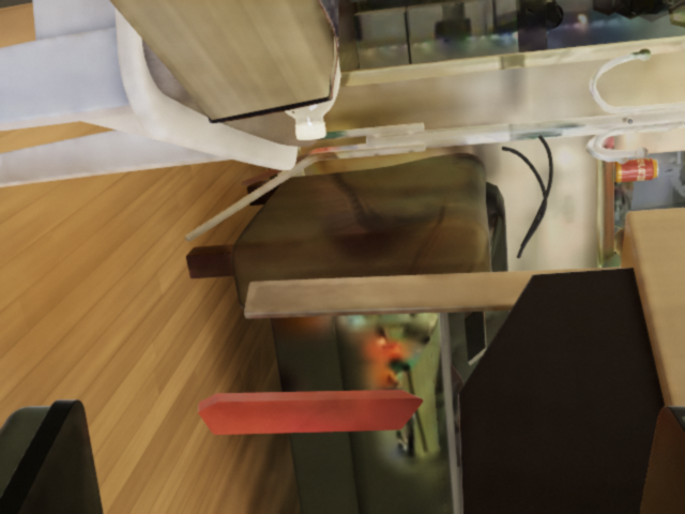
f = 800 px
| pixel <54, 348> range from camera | 1.25 meters |
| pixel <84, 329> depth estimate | 1.34 meters |
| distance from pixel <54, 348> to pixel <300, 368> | 0.66 meters |
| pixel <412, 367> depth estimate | 1.74 meters |
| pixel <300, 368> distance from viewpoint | 1.79 meters |
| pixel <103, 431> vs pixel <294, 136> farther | pixel <103, 431> |
